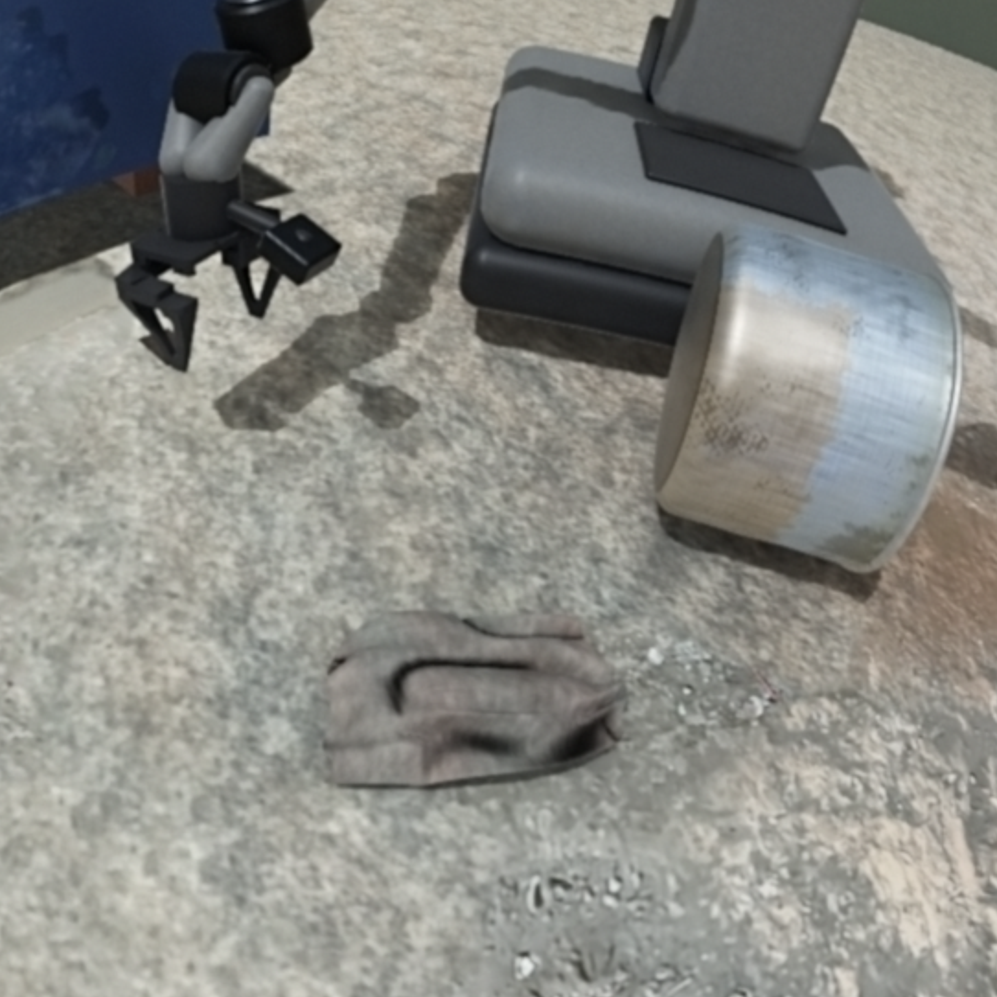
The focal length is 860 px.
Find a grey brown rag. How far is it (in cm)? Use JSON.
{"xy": [400, 688], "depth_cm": 53.7}
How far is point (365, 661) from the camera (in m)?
0.542
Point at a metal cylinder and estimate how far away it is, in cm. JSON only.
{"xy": [861, 374], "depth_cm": 50.8}
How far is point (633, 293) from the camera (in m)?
0.730
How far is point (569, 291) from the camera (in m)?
0.733
